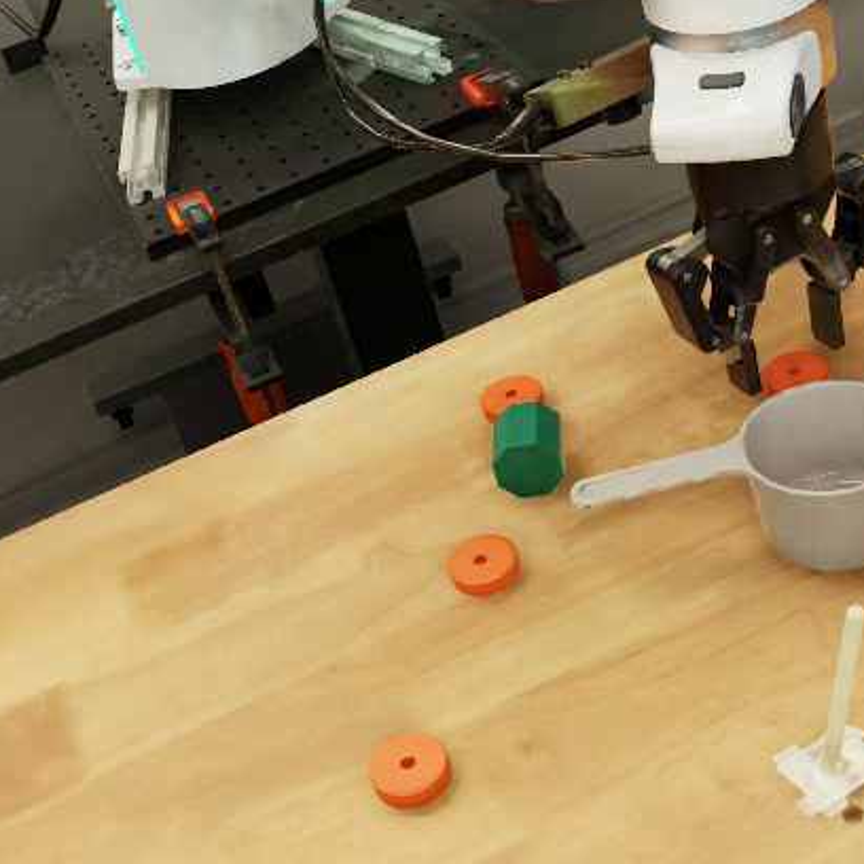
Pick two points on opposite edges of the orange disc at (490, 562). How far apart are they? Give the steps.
Real size ≈ 3.7 cm
Edges: (451, 576), (518, 553)
Size in pixels = √((518 − 451)² + (576 − 553)²) = 71 px
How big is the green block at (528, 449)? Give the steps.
Real size ≈ 5.2 cm
Edges: (528, 402), (528, 497)
Size in pixels = 497 − 402 = 95 px
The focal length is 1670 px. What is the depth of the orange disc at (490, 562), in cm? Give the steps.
Depth = focal length × real size / size in pixels = 1670 × 3.7 / 71 = 87.0 cm
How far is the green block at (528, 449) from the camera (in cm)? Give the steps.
Depth = focal length × real size / size in pixels = 1670 × 5.2 / 95 = 91.4 cm
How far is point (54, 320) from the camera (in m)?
1.102
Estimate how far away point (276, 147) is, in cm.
119.6
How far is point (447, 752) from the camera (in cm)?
78.1
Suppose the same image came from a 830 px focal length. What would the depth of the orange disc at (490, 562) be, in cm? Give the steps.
Depth = focal length × real size / size in pixels = 830 × 3.7 / 71 = 43.3 cm
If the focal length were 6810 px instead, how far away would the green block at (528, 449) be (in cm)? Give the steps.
Depth = focal length × real size / size in pixels = 6810 × 5.2 / 95 = 372.8 cm
